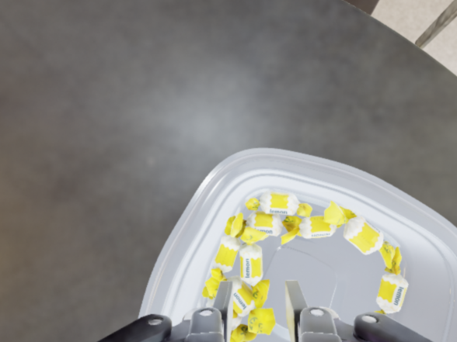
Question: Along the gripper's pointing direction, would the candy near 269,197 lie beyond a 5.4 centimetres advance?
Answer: Nope.

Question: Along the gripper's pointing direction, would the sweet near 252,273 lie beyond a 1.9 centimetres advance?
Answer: Yep.

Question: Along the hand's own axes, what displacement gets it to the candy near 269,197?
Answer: Right by 0.7 centimetres, up by 5.1 centimetres, forward by 3.9 centimetres.

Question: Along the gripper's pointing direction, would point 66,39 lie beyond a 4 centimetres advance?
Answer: Yep.

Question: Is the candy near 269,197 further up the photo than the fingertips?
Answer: Yep.

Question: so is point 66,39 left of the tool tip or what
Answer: Yep.

